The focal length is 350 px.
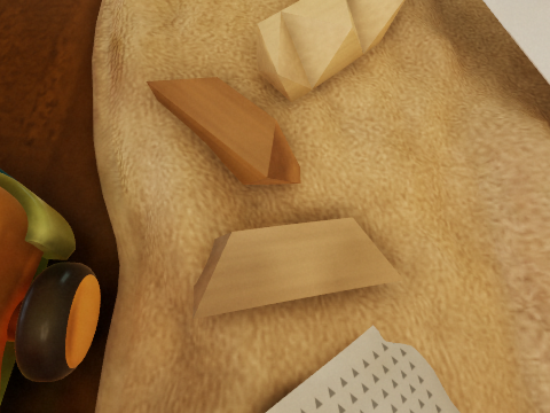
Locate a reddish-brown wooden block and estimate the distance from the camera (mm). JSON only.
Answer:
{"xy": [212, 107], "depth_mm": 125}

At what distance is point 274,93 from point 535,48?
0.10 meters

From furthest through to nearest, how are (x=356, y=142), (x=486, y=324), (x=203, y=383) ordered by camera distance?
(x=356, y=142), (x=486, y=324), (x=203, y=383)

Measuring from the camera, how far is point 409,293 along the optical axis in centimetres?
11.5

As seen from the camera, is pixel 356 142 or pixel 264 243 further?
pixel 356 142

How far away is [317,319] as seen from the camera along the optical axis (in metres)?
0.10

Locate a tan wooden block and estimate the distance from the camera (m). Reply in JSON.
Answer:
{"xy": [275, 250], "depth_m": 0.096}

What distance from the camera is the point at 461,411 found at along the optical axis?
10.2cm

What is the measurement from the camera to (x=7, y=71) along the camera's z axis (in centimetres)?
14.9

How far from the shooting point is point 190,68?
0.15 m

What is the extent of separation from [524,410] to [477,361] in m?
0.02

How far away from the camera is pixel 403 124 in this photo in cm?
14.3

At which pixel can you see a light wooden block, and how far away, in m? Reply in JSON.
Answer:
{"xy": [337, 28], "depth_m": 0.134}

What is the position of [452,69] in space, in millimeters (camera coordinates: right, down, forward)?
(82, -63, 156)

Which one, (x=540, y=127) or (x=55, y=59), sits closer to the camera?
(x=540, y=127)

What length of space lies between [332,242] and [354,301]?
2.3cm

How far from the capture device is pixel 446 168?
13.9 cm

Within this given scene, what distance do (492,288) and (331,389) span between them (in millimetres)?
73

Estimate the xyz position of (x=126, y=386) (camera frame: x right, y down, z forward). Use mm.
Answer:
(-43, 53, 103)

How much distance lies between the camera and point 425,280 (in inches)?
4.64
